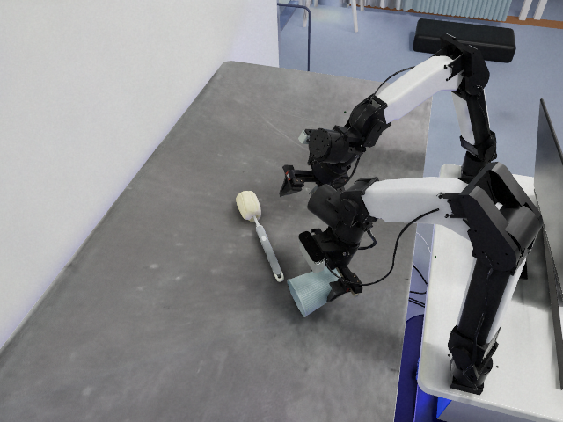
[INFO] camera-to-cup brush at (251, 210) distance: 113 cm
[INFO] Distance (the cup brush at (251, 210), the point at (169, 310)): 30 cm
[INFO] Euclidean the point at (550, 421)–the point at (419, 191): 52 cm
